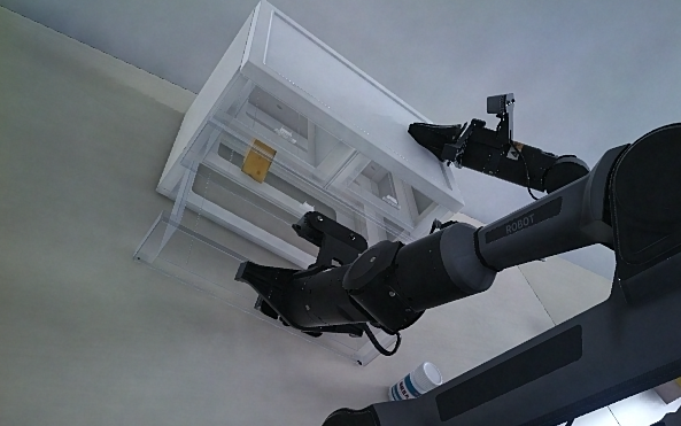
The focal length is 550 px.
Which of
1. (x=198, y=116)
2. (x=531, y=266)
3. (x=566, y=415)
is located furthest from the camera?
(x=531, y=266)

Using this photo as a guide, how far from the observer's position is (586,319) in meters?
0.319

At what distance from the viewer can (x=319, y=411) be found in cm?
65.0

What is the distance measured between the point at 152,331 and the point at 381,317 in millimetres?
258

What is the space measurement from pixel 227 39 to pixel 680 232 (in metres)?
0.814

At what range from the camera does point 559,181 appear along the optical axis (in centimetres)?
73.4

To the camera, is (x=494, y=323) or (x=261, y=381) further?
(x=494, y=323)

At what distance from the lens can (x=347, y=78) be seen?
818 millimetres

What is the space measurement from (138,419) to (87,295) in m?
0.140

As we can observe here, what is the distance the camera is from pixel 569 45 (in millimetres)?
1154

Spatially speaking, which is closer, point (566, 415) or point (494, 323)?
point (566, 415)

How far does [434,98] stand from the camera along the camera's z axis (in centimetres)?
115.4

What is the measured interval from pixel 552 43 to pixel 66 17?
0.908 m

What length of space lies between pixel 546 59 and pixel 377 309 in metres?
0.899

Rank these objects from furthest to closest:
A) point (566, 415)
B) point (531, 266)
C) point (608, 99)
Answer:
point (531, 266)
point (608, 99)
point (566, 415)

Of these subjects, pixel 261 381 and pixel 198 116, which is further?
pixel 198 116

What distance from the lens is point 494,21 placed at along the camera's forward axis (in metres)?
1.059

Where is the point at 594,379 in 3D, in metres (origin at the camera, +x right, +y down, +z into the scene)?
(0.142, 0.093, 0.307)

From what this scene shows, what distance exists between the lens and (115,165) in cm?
71.8

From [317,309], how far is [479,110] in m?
0.819

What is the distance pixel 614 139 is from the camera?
142.3 centimetres

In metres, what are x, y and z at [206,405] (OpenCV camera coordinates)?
(-0.137, 0.197, 0.556)

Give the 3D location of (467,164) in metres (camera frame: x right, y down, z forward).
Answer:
(0.183, -0.069, 0.790)
